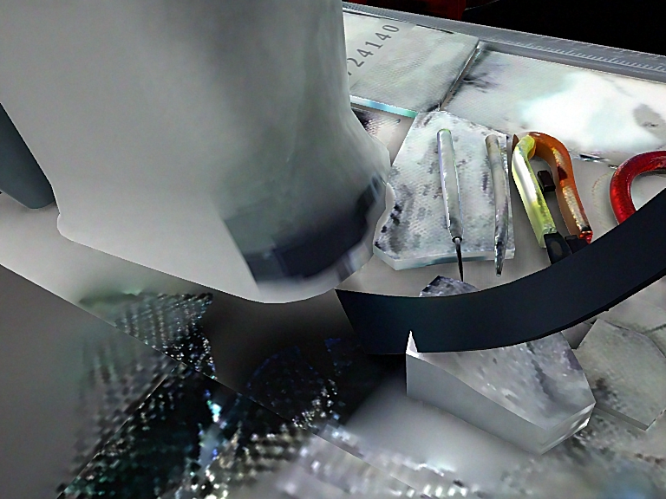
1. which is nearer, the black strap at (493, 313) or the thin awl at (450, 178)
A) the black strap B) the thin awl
A
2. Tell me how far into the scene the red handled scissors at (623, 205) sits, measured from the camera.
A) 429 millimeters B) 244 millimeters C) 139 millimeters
B
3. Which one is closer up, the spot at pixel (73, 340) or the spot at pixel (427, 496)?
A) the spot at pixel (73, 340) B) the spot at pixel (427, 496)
B
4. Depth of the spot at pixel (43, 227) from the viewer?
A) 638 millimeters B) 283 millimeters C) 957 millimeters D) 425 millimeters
B
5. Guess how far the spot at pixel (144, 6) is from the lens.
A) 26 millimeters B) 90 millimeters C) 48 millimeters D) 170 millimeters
D
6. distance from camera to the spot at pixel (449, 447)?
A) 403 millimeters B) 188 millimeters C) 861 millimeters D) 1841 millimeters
B
